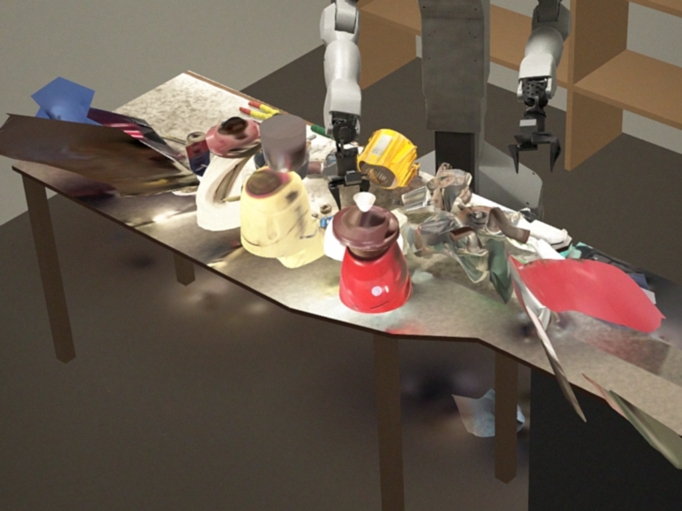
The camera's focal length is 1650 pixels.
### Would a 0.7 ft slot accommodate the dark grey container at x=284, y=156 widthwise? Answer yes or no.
yes

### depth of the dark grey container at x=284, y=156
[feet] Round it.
14 ft

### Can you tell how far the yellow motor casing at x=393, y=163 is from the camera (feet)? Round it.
15 ft

